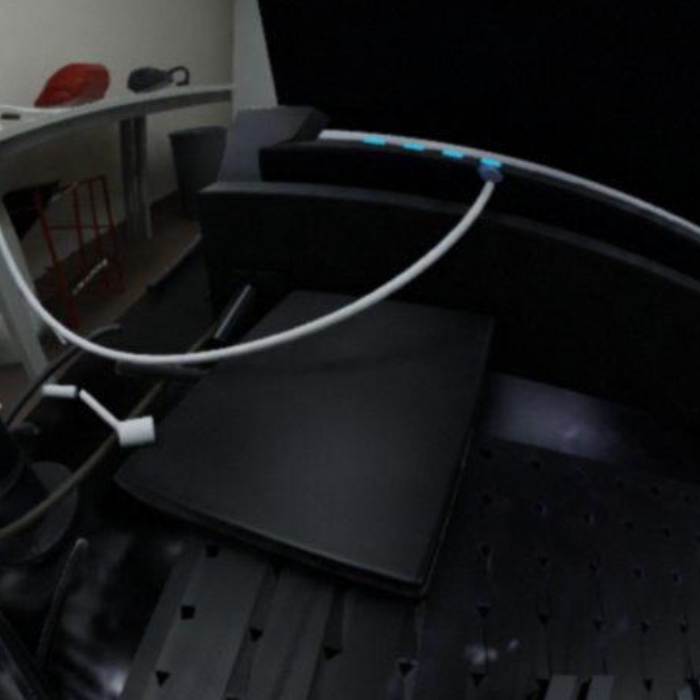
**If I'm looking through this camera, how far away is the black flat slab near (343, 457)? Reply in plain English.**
The distance from the camera to the black flat slab near (343, 457) is 148 millimetres.

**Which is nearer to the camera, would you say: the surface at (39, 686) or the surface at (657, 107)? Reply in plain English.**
Of the surface at (657, 107) and the surface at (39, 686), the one nearer the lens is the surface at (39, 686).

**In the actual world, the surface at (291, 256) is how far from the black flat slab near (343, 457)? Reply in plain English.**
Measured point to point, the surface at (291, 256) and the black flat slab near (343, 457) are 135 millimetres apart.

